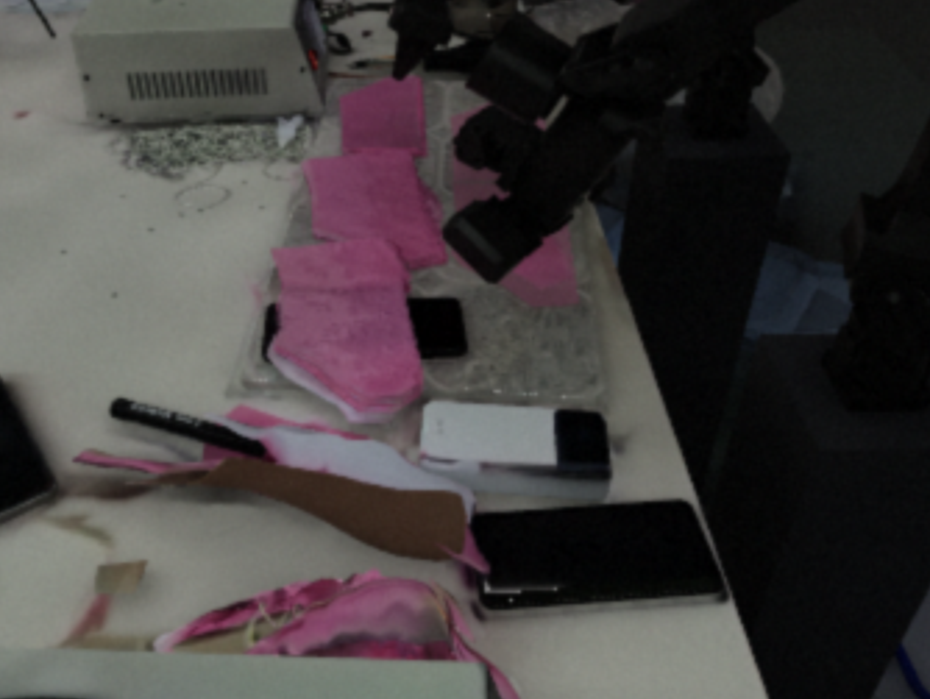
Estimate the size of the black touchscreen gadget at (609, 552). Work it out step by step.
Actual span ~ 15.1 cm
Edges: (487, 562), (709, 545)
Span in the image = sqrt((709 - 487)**2 + (562 - 545)**2) = 223 px
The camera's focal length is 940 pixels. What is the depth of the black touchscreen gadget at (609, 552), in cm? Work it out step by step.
Distance = focal length * actual span / span in the image = 940 * 15.1 / 223 = 63.7 cm
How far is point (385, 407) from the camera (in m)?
0.735
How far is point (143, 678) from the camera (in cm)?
44.1
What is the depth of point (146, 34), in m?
1.103
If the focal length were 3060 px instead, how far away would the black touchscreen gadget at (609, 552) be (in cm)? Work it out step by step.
Distance = focal length * actual span / span in the image = 3060 * 15.1 / 223 = 207.2 cm
